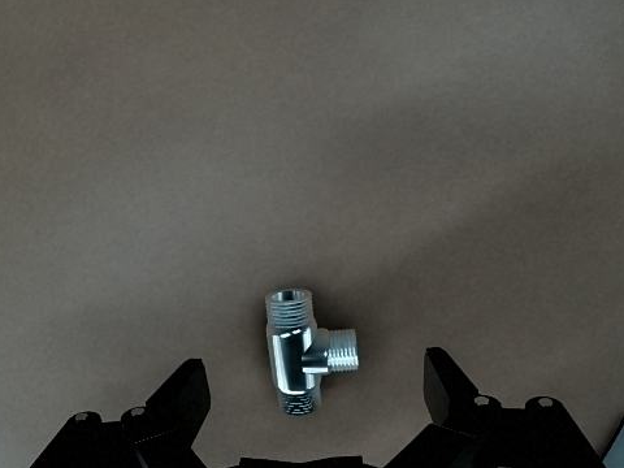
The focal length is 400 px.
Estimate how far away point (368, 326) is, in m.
0.185
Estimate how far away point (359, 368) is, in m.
0.190
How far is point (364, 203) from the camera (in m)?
0.175
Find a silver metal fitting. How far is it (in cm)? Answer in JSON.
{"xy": [300, 349], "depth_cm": 16.4}
